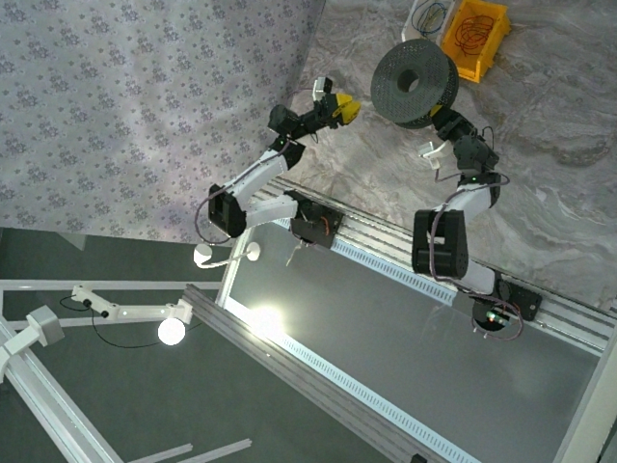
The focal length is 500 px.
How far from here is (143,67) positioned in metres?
1.348

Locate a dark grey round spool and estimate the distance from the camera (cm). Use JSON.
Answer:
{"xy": [415, 69], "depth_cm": 117.9}

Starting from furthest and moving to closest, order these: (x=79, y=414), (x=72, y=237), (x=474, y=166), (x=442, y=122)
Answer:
(x=72, y=237) > (x=442, y=122) > (x=474, y=166) > (x=79, y=414)

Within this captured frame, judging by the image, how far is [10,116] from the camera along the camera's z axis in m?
1.151

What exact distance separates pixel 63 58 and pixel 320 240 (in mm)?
867

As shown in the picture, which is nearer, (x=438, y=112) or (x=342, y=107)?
(x=438, y=112)

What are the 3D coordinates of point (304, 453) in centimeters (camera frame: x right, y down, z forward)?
(-2.1, 111.3, 251.5)

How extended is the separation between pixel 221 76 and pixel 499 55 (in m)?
0.800

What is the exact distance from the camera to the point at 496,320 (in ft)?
4.121

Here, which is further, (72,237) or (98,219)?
(72,237)

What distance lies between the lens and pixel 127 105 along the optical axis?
1353 millimetres

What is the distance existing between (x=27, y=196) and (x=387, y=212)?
95.8 cm

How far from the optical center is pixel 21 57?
1.128m

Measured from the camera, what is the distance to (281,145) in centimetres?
136.4

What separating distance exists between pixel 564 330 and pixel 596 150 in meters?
0.418

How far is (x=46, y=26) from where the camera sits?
114.4 centimetres

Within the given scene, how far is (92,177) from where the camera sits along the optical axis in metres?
1.348

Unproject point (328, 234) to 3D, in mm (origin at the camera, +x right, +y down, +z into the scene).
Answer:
(62, 11, 1582)
